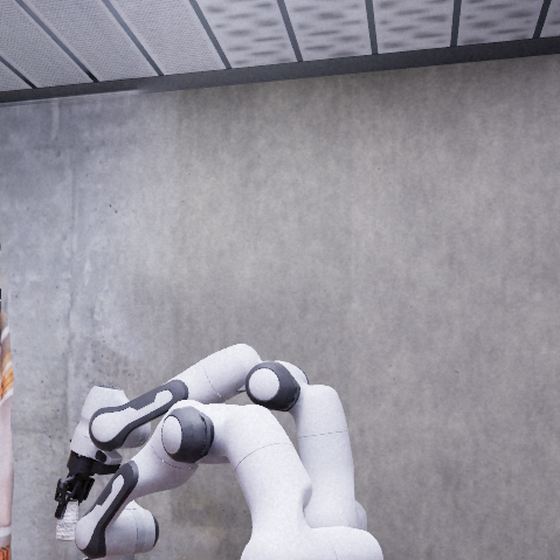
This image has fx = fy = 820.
Which is nearer to the camera, would you say: the point at (88,512) or the point at (504,506)?
A: the point at (88,512) B: the point at (504,506)
A
Give me the range from the camera to the point at (95,284).
A: 164 centimeters B: 248 centimeters
B
the depth at the point at (26,302)?
A: 251 centimeters B: 128 centimeters
A
